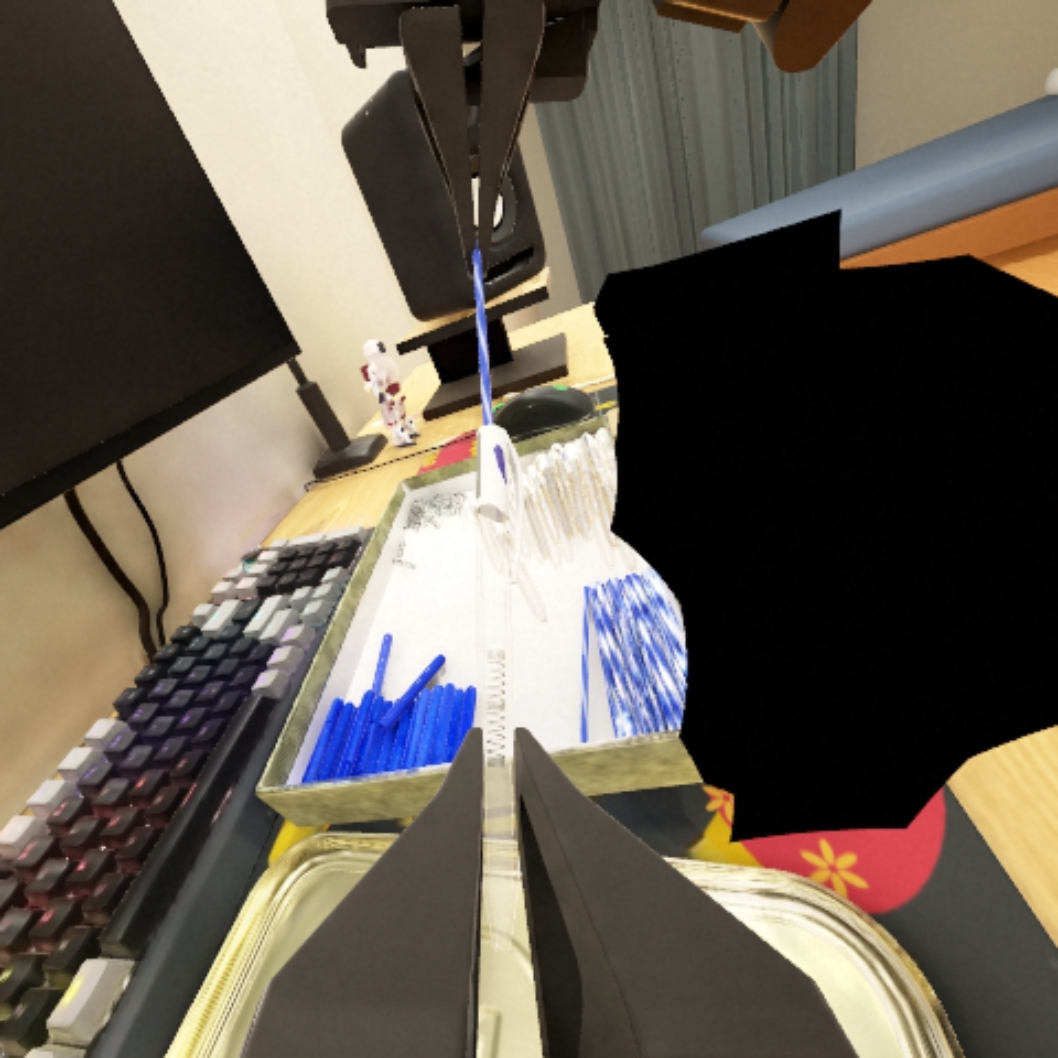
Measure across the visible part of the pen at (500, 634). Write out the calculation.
Actual span ~ 13.0 cm
Opposite edges: (500, 427), (500, 951)
Span in the image = 951 - 427 = 524 px
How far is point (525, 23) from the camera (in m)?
0.156
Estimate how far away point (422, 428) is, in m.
0.720
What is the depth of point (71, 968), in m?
0.184
